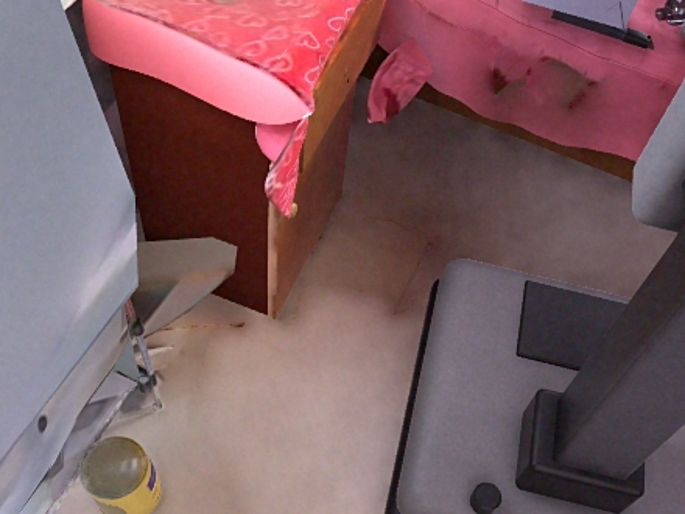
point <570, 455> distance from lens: 100.4 cm
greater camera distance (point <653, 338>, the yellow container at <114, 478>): The yellow container at <114, 478>
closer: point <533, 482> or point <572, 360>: Point <533, 482>
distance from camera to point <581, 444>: 97.3 cm
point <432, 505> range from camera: 107.5 cm
